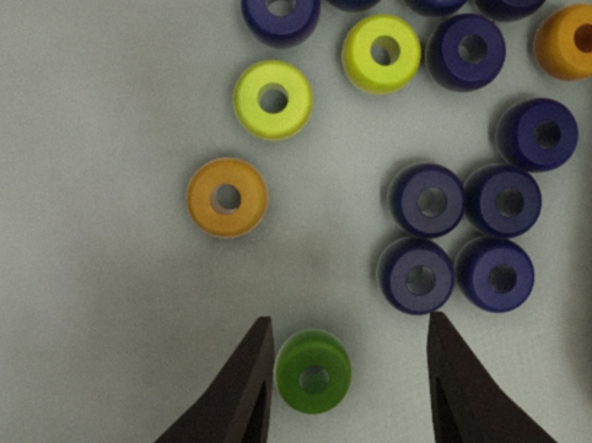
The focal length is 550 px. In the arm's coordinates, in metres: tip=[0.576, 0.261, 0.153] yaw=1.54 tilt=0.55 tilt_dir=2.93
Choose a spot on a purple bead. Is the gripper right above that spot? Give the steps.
Purple bead: at (516, 287)
Where the gripper would land: (328, 270)
Offset right in the picture ≈ 0.068 m
Offset up in the picture ≈ -0.004 m
Picture right, in the arm's axes = (cos(yaw), sin(yaw)) = (cos(1.54), sin(1.54)) = (0.031, 1.000)
Picture up, in the arm's axes = (-sin(yaw), cos(yaw)) = (-1.000, 0.031)
Move = offset right × picture right + offset up × picture up = 0.068 × (0.031, 1.000) + (-0.004) × (-1.000, 0.031) = (0.006, 0.068) m
Target = tip + move = (0.576, 0.261) + (0.006, 0.068) = (0.582, 0.329) m
Distance to move = √(0.006² + 0.068²) = 0.068 m
Lined up (within 0.02 m)? 0.068 ≥ 0.02, so no
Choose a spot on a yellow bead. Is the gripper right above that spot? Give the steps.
Yellow bead: at (276, 80)
Where the gripper would land: (328, 270)
Offset right in the picture ≈ -0.019 m
Offset up in the picture ≈ 0.070 m
Picture right, in the arm's axes = (cos(yaw), sin(yaw)) = (cos(1.54), sin(1.54)) = (0.031, 1.000)
Picture up, in the arm's axes = (-sin(yaw), cos(yaw)) = (-1.000, 0.031)
Move = offset right × picture right + offset up × picture up = -0.019 × (0.031, 1.000) + 0.070 × (-1.000, 0.031) = (-0.071, -0.017) m
Target = tip + move = (0.576, 0.261) + (-0.071, -0.017) = (0.505, 0.244) m
Distance to move = √((-0.071)² + (-0.017)²) = 0.073 m
Lined up (within 0.02 m)? 0.073 ≥ 0.02, so no
